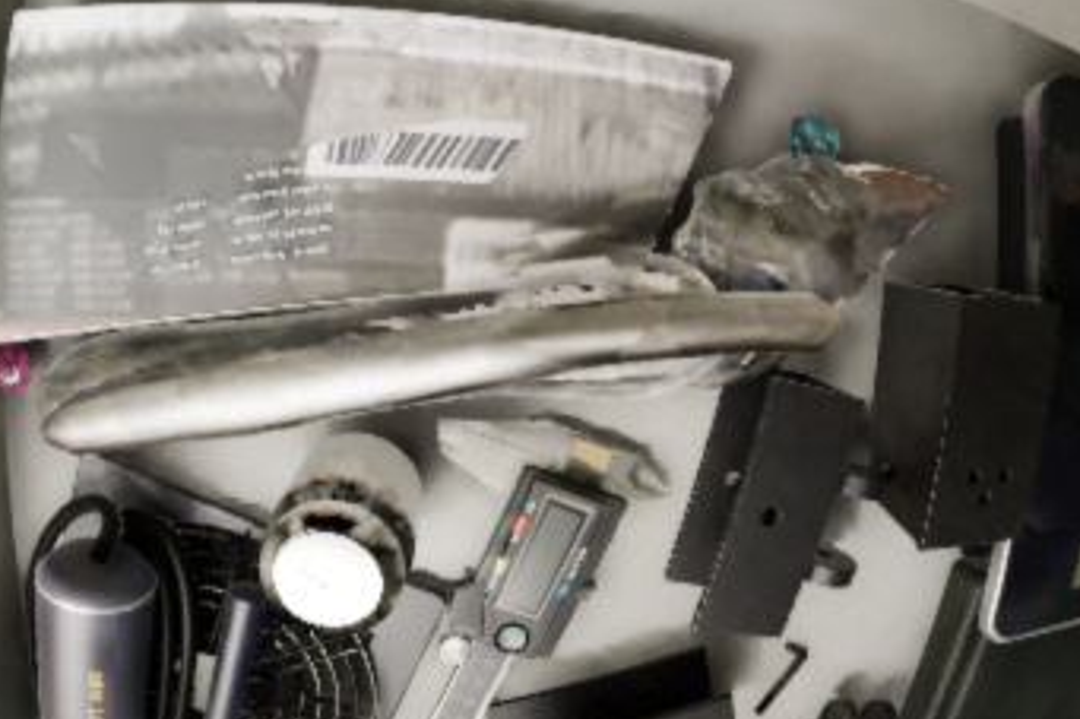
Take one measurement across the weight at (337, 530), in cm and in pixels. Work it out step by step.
True span ≈ 3.7 cm
Opposite edges: (276, 506), (411, 561)
Span in the image = √((411 - 276)² + (561 - 506)²) = 146 px
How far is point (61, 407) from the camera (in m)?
0.191
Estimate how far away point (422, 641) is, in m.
0.230
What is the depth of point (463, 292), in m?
0.187
